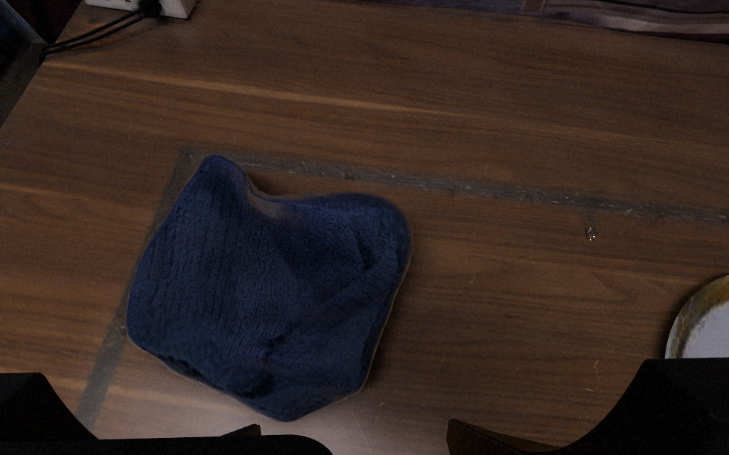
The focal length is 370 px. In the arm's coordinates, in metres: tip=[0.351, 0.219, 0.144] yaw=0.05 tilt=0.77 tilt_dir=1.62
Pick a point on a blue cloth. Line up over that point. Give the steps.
Blue cloth: pixel (312, 259)
Where the gripper would land: (354, 404)
Gap right in the picture ≈ -0.034 m
Gap up in the picture ≈ 0.114 m
Picture right, in the arm's axes = (cos(yaw), sin(yaw)) = (cos(0.05), sin(0.05)) = (0.999, 0.050)
Picture up, in the arm's axes = (-sin(yaw), cos(yaw)) = (-0.050, 0.999)
Move = gap right · picture right + gap up · picture up = -0.034 · (0.999, 0.050) + 0.114 · (-0.050, 0.999) = (-0.040, 0.112) m
Goal = tip + move = (0.351, 0.219) + (-0.040, 0.112) = (0.311, 0.331) m
Distance to move = √((-0.040)² + 0.112²) = 0.119 m
Already lined up (within 0.02 m)? 0.119 ≥ 0.02, so no
